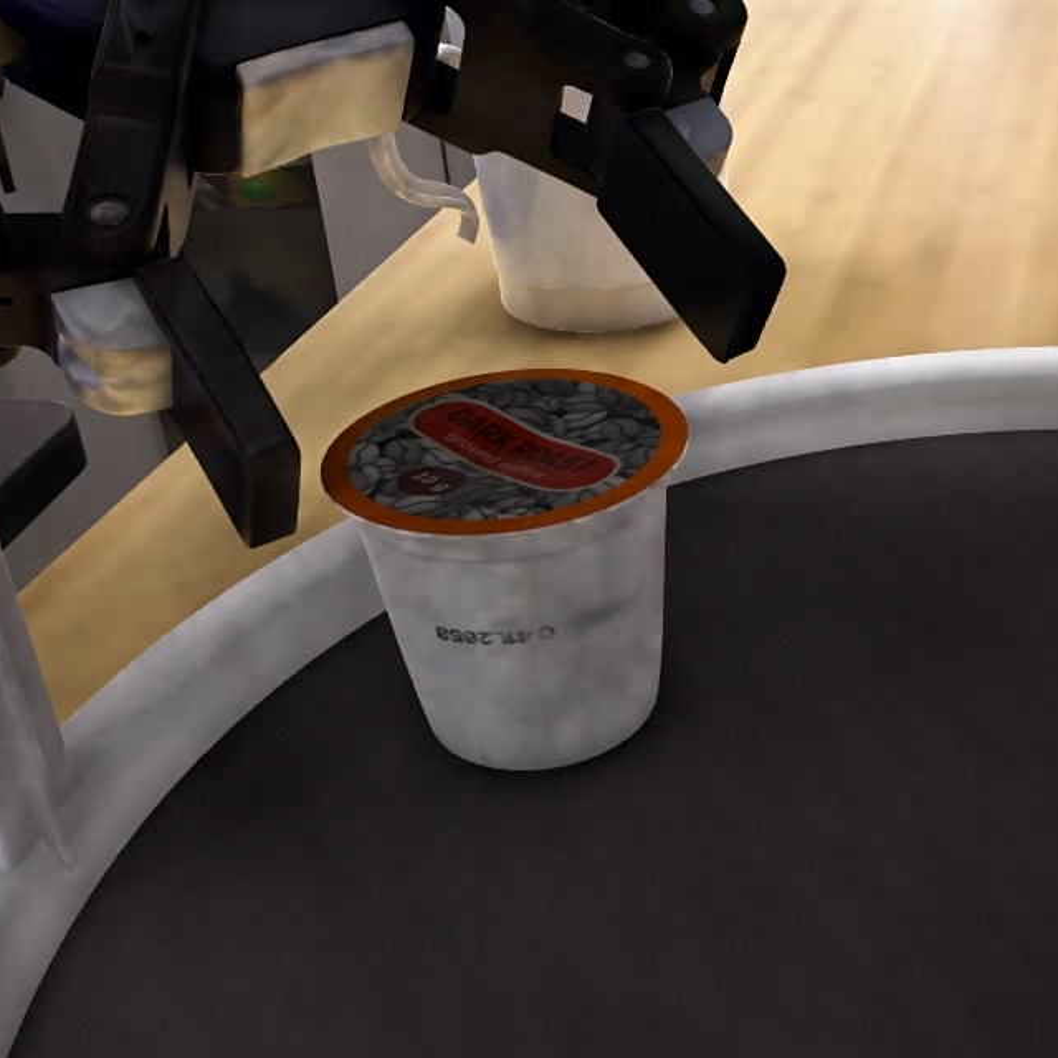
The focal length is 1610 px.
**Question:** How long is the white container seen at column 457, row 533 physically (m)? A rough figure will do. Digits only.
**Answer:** 0.06

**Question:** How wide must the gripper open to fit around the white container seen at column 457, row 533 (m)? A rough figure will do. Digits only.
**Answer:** 0.04

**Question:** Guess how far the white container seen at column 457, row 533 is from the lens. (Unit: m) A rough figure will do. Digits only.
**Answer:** 0.20

